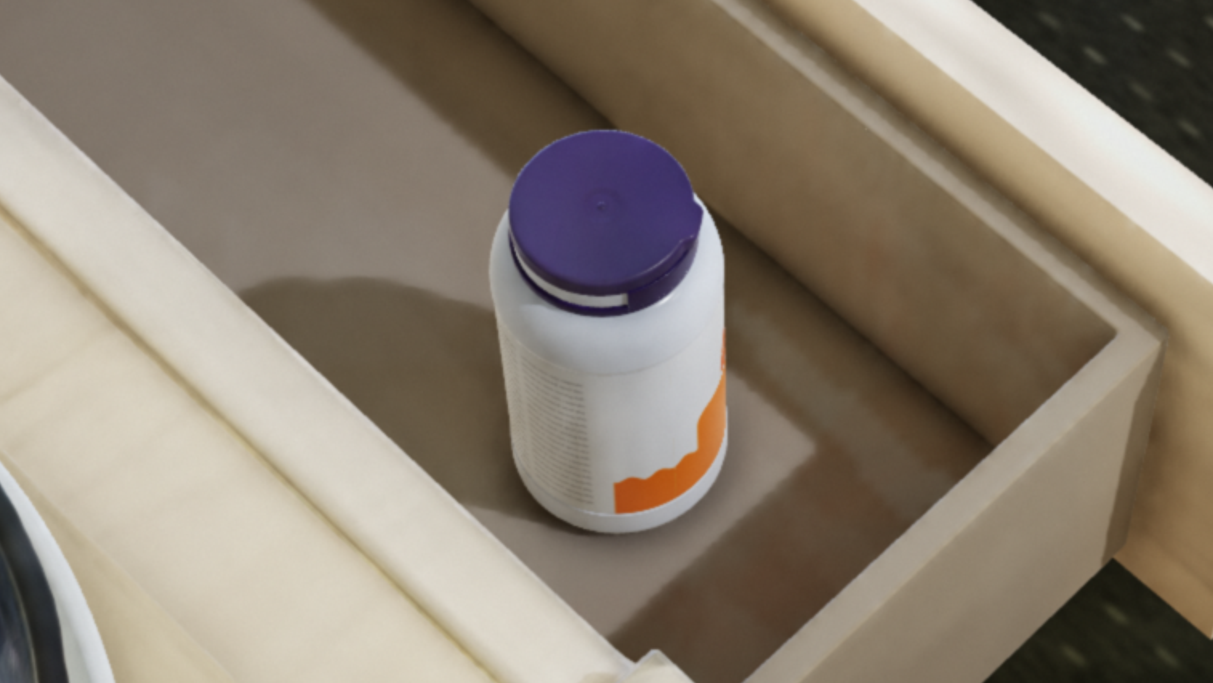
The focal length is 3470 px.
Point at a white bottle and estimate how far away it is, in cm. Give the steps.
Position in the image: (640, 416)
Edges: (504, 376), (723, 358)
Apparent size = √((723 - 504)² + (376 - 358)²) = 220 px
Physical size ≈ 4.8 cm
Depth = focal length · physical size / apparent size = 3470 · 4.8 / 220 = 75.7 cm
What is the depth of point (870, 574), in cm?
69.5
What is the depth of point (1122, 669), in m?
1.385
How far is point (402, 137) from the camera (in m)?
0.856
